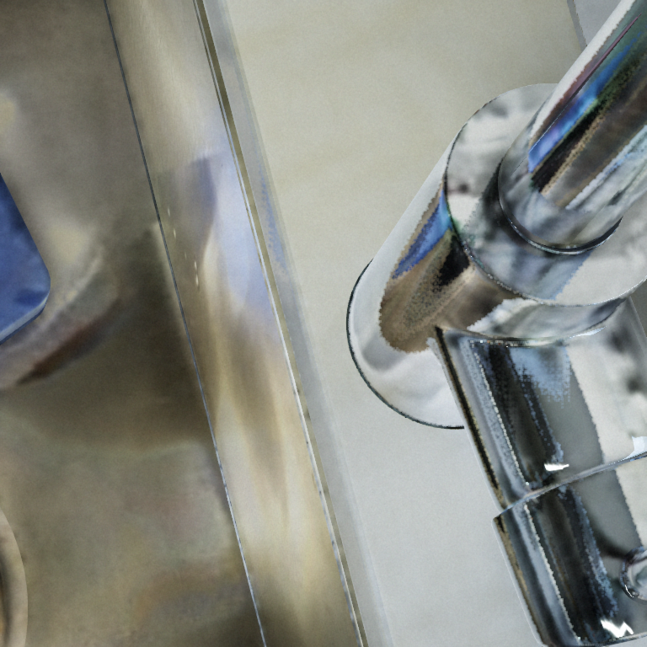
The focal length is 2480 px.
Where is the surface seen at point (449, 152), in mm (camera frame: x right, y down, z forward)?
(28, -38, 547)

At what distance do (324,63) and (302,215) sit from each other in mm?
44

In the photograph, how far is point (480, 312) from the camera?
21.94 inches

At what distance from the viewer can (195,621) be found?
2.586 feet

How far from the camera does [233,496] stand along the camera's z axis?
0.792 metres

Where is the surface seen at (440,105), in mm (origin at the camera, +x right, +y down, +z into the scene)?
(31, -59, 669)

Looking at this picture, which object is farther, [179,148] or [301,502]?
[179,148]

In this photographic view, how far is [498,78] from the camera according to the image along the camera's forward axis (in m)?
0.675

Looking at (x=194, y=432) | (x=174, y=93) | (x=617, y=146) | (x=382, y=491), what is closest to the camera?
(x=617, y=146)

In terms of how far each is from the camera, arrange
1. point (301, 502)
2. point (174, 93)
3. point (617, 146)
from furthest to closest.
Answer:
point (174, 93) > point (301, 502) > point (617, 146)

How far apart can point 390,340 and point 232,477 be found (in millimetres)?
188

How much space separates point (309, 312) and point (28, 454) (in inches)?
7.17

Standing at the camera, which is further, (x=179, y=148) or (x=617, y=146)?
(x=179, y=148)

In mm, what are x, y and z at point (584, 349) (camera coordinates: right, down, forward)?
(59, 6, 565)

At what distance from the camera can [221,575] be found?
2.601ft

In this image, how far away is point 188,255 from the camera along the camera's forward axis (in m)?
0.784

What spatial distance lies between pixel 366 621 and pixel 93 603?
0.560 feet

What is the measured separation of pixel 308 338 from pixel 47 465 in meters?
0.179

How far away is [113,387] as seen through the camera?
0.805 meters

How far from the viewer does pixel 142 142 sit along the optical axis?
82.6 centimetres

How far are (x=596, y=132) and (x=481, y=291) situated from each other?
2.78 inches

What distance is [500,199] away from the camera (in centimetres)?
54.2

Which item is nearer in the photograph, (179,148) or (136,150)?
(179,148)
